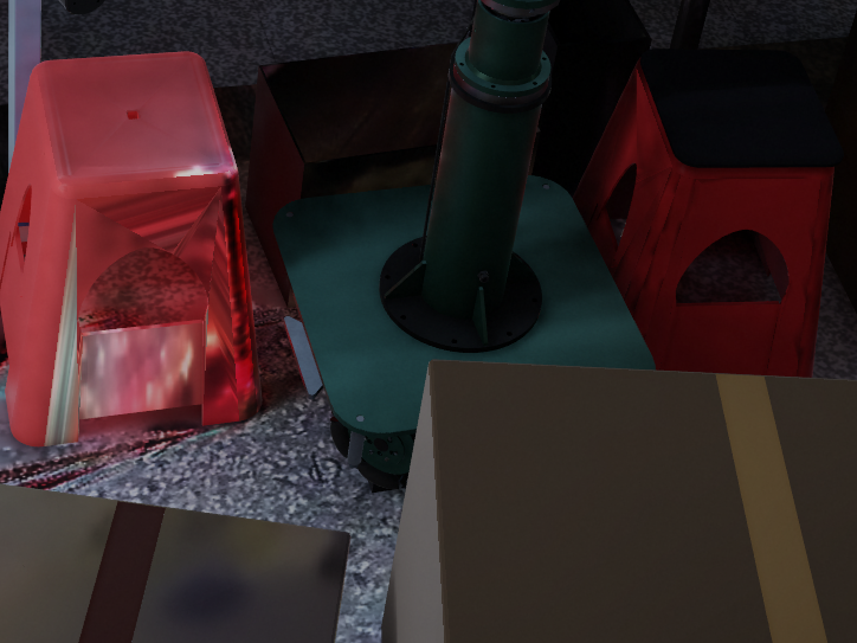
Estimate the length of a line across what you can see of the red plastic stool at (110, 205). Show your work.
Physical span ~ 54.3 cm
Opposite edges: (95, 56), (132, 413)
Apparent span = sqrt((132 - 95)**2 + (413 - 56)**2) = 359 px
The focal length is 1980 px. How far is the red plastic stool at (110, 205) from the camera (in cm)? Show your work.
Depth = focal length * physical span / apparent span = 1980 * 54.3 / 359 = 299.5 cm
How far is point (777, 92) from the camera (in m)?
3.192
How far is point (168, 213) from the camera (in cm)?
285.3
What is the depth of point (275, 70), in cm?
331.4
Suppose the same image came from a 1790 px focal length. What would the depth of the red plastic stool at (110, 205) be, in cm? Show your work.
Depth = focal length * physical span / apparent span = 1790 * 54.3 / 359 = 270.7 cm
